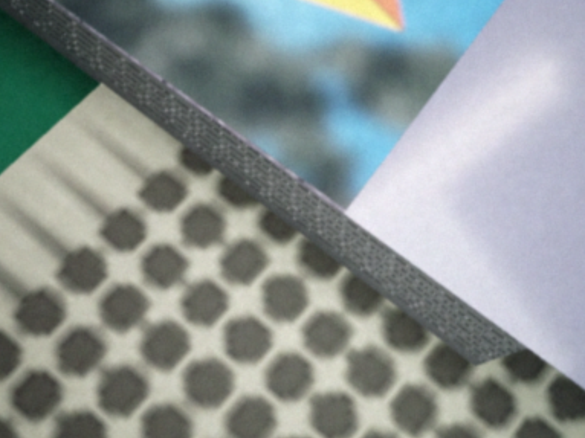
Q1. How far back from the lens is point <397, 392>, in millimetres?
A1. The picture puts point <397, 392> at a depth of 148 millimetres.

Q2. Quick one: depth of point <524, 432>, in millimetres?
A2. Point <524, 432> appears at a camera distance of 147 millimetres.

Q3. Is point <161, 14> nearer to the point the photo was taken from than point <124, 348>?
A3. Yes.

Q4. Which lies at a shorter distance from the camera: point <294, 225> or point <306, 12>?
A4. Between point <306, 12> and point <294, 225>, the nearer to the camera turns out to be point <306, 12>.

